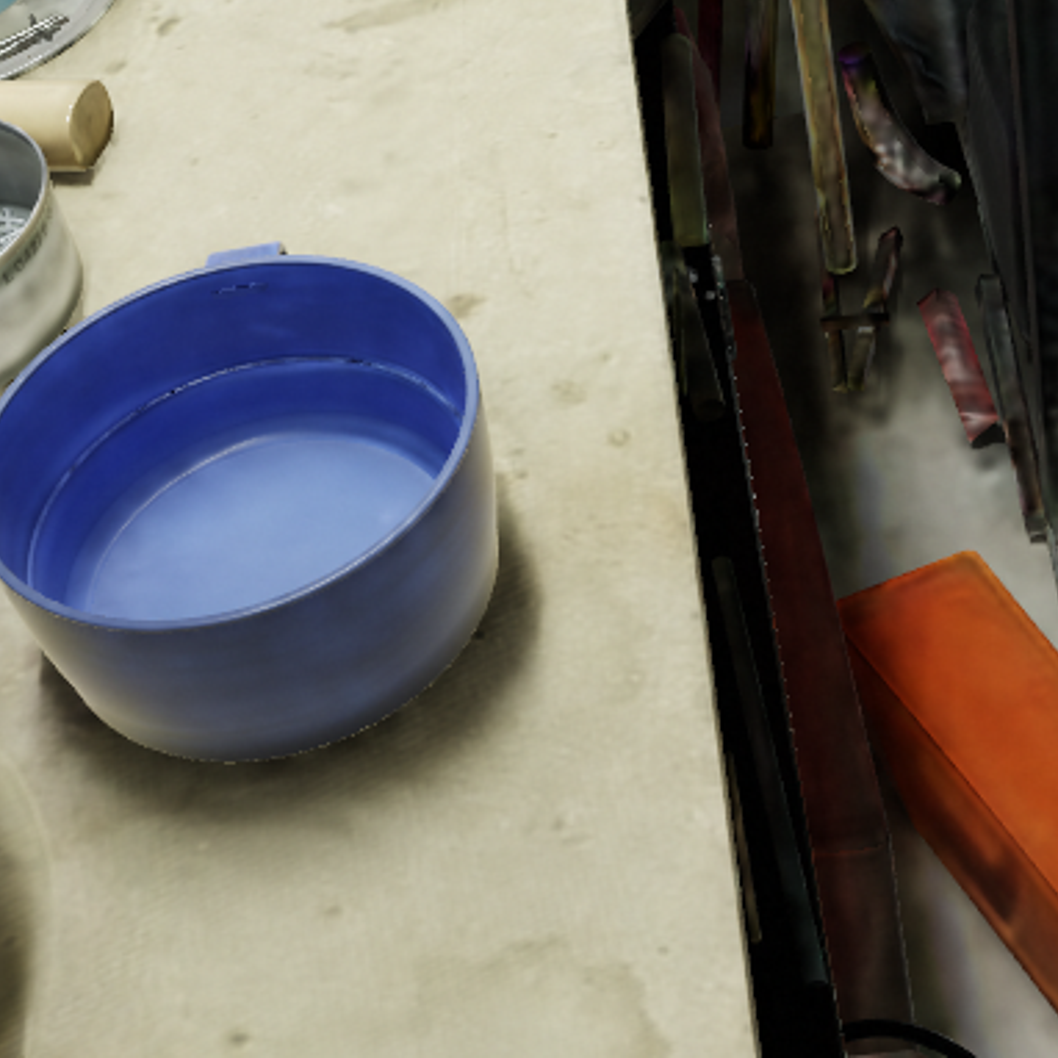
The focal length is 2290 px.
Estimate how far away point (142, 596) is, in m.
0.50
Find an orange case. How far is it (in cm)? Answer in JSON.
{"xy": [973, 724], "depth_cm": 144.2}
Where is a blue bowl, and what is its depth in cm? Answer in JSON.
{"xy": [270, 411], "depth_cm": 52.5}
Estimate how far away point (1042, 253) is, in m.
1.45
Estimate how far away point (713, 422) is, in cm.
72.9
